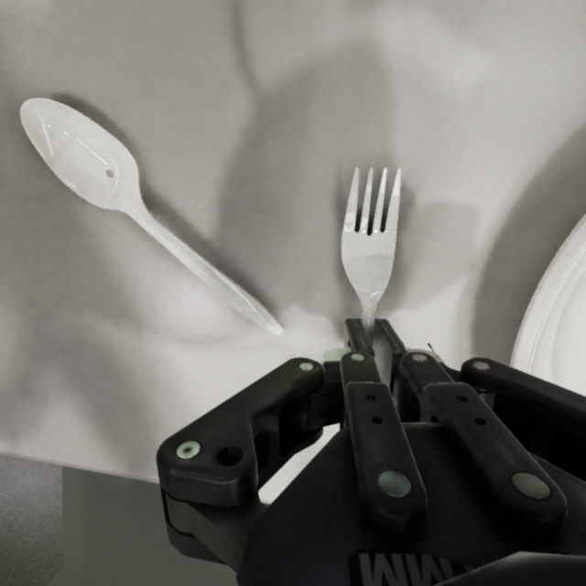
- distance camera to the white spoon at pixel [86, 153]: 15 centimetres.
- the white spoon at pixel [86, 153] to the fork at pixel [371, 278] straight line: 14 centimetres.
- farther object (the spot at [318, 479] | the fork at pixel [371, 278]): The fork at pixel [371, 278].
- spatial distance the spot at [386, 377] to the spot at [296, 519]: 8 centimetres.
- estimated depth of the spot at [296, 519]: 7 centimetres.
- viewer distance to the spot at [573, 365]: 18 centimetres.
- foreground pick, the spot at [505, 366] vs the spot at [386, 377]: The spot at [505, 366].
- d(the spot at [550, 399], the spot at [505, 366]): 2 centimetres.
